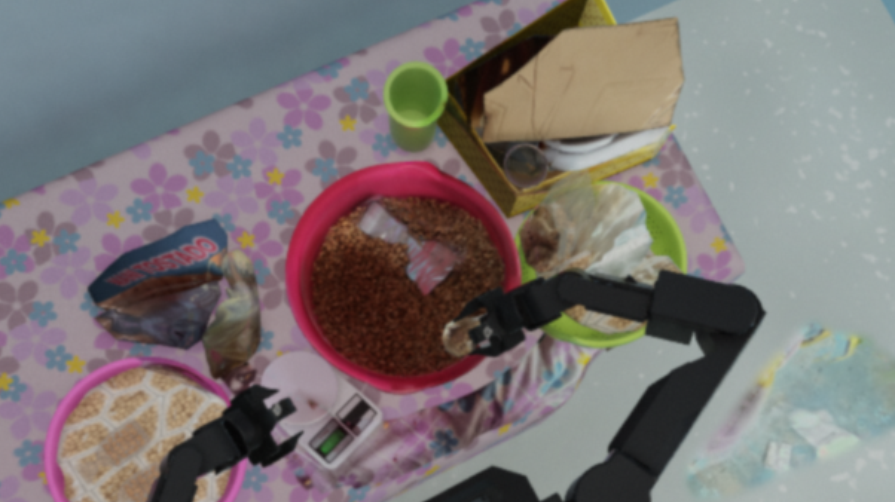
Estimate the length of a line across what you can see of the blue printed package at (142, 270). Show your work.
Real size ≈ 27.2 cm
Edge pixels: (88, 287), (227, 245)
Size in the image = √((227 − 88)² + (287 − 245)²) = 145 px
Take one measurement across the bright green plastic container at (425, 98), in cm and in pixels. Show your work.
Real size ≈ 11.0 cm
Edge pixels: (385, 106), (444, 106)
Size in the image = 444 − 385 = 59 px
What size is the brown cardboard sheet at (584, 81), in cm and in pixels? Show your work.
Real size ≈ 38.4 cm
Edge pixels: (486, 92), (683, 71)
Size in the image = √((683 − 486)² + (92 − 71)²) = 198 px
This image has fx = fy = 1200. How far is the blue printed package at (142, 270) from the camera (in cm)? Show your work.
Depth = focal length × real size ÷ size in the image = 1200 × 27.2 ÷ 145 = 225.1 cm
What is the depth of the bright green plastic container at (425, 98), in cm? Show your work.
Depth = focal length × real size ÷ size in the image = 1200 × 11.0 ÷ 59 = 223.7 cm
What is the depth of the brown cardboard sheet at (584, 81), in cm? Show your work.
Depth = focal length × real size ÷ size in the image = 1200 × 38.4 ÷ 198 = 232.7 cm
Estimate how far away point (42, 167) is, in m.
2.542
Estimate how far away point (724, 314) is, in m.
1.897
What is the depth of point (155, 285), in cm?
225.6
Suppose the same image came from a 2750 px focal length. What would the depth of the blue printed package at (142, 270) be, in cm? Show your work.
Depth = focal length × real size ÷ size in the image = 2750 × 27.2 ÷ 145 = 515.9 cm
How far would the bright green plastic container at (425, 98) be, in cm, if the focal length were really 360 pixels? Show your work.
Depth = focal length × real size ÷ size in the image = 360 × 11.0 ÷ 59 = 67.1 cm
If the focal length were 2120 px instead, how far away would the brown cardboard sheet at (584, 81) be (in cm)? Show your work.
Depth = focal length × real size ÷ size in the image = 2120 × 38.4 ÷ 198 = 411.2 cm
